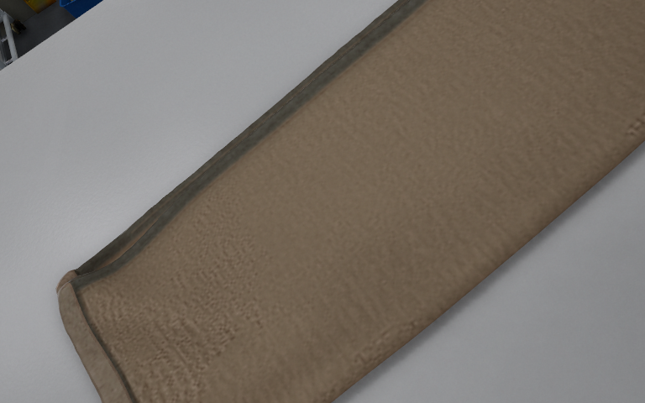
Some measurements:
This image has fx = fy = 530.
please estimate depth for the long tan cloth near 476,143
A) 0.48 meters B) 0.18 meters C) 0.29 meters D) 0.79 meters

C

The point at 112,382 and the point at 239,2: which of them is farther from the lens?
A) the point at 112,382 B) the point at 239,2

B

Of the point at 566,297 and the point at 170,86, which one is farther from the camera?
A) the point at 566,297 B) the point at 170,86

B

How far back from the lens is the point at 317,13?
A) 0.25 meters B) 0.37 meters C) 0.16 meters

B

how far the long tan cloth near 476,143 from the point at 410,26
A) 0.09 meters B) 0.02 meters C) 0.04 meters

A

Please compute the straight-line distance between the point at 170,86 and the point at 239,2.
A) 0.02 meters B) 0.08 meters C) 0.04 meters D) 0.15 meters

B

